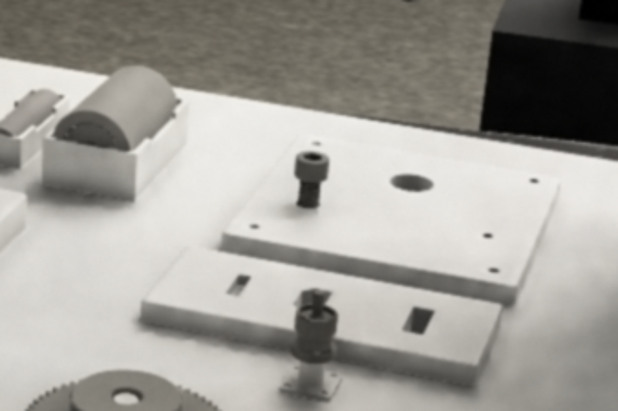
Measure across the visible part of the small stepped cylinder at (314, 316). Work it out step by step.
Actual size ≈ 2.4 cm
Edge pixels: (312, 363), (316, 290)
Size in the image = √((316 − 312)² + (363 − 290)²) = 73 px
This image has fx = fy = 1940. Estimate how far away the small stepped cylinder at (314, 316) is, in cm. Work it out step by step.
Depth = focal length × actual size ÷ size in the image = 1940 × 2.4 ÷ 73 = 63.8 cm
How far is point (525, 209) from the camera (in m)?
0.750
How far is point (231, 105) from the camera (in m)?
0.852
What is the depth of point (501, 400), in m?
0.630
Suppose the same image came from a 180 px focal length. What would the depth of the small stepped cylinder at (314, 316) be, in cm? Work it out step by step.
Depth = focal length × actual size ÷ size in the image = 180 × 2.4 ÷ 73 = 5.9 cm
